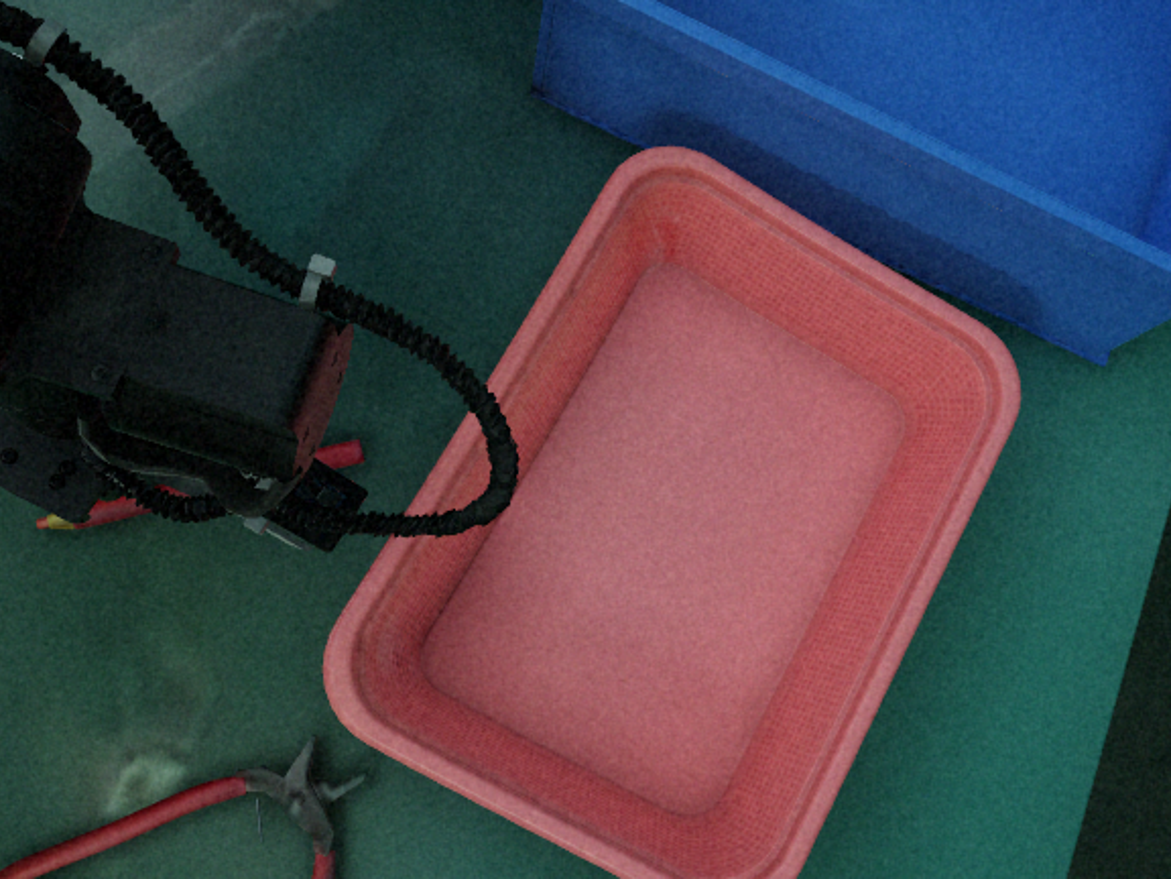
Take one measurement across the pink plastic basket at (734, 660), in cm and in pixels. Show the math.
Actual size ≈ 29.4 cm
Edge pixels: (519, 825), (868, 256)
Size in pixels = √((868 - 519)² + (825 - 256)²) = 668 px
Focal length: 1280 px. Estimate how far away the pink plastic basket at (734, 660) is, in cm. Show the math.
Depth = focal length × actual size / size in pixels = 1280 × 29.4 / 668 = 56.3 cm
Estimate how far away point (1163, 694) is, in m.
1.43
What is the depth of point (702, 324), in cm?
63.8
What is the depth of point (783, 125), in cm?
58.5
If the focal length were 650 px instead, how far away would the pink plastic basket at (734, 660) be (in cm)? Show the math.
Depth = focal length × actual size / size in pixels = 650 × 29.4 / 668 = 28.6 cm
